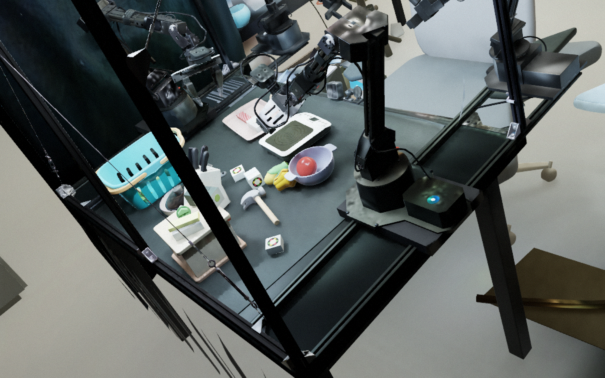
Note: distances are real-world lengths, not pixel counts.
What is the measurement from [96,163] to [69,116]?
0.203m

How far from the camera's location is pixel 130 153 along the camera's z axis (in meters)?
1.795

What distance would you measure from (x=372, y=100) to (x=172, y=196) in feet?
2.447

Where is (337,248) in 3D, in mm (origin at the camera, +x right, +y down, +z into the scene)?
(78, 133, 1313)

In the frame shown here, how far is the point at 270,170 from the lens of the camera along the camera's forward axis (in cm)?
157.6

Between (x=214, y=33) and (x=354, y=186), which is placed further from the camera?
(x=214, y=33)

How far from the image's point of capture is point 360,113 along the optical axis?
171.9 centimetres

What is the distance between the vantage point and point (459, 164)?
1396 mm

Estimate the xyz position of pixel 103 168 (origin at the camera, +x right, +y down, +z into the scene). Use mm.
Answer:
(-587, -62, 1754)

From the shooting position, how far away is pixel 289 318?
1.218 meters

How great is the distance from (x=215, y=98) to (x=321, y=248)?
3.234 feet

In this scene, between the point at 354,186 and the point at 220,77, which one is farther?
the point at 220,77

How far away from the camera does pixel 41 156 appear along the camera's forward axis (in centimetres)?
188.4

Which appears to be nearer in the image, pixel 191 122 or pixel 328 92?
pixel 328 92

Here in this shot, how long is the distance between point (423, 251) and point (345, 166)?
41.1cm

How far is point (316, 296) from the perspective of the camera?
1.238 metres

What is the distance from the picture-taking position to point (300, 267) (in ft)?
4.332
